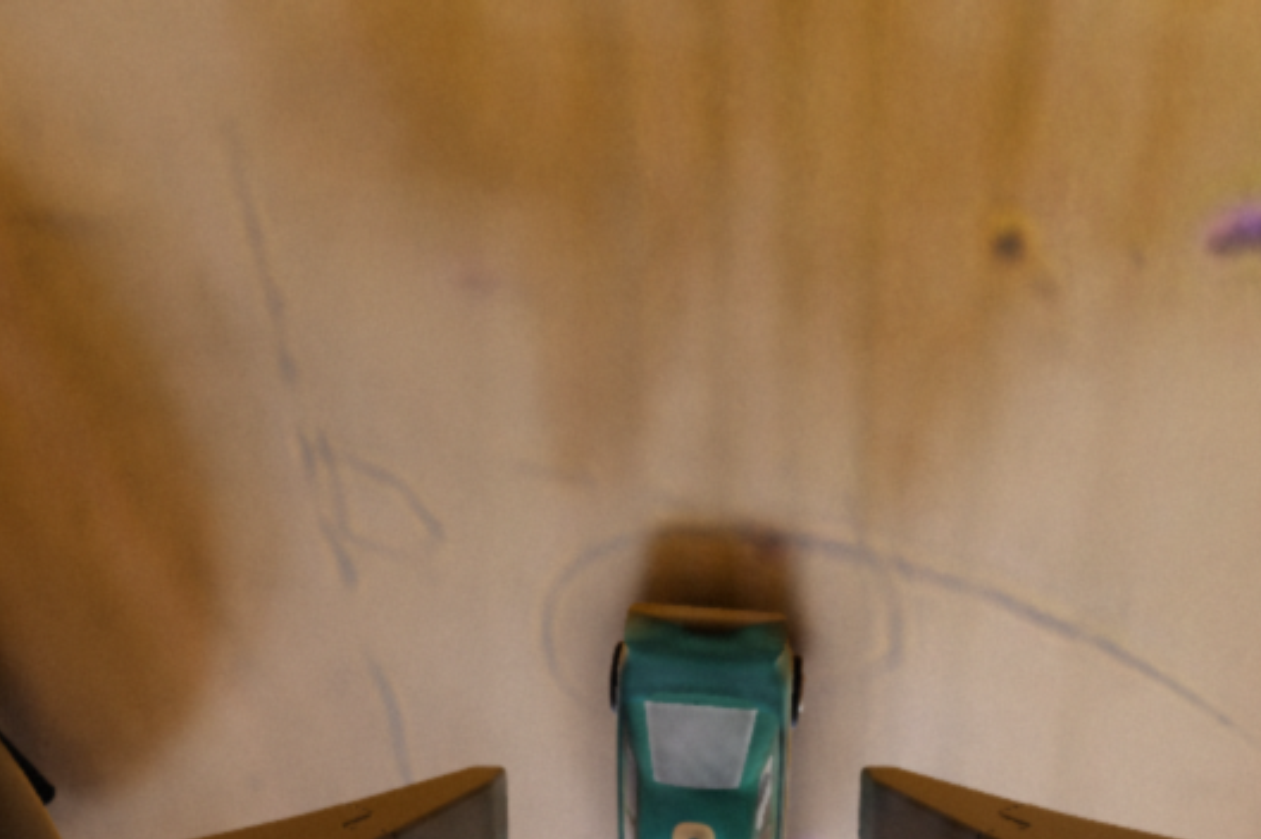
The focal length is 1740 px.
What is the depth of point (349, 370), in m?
0.218
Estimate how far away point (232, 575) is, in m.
0.239
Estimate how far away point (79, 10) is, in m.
0.194
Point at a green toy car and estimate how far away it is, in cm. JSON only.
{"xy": [742, 711], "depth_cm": 22.3}
